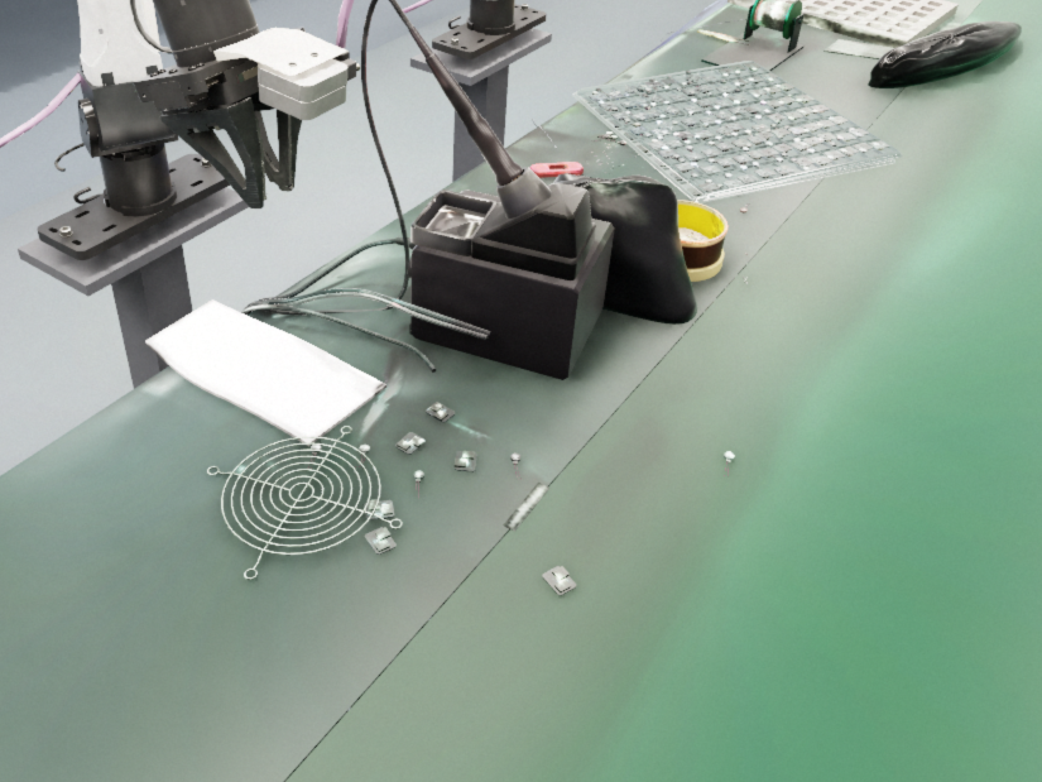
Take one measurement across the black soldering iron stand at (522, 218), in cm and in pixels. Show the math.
Physical span ≈ 14.4 cm
Opposite edges: (433, 197), (594, 235)
Apparent span = √((594 − 433)² + (235 − 197)²) = 165 px
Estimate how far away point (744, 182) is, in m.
1.119
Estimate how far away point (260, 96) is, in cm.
60.2
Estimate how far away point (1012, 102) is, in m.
1.347
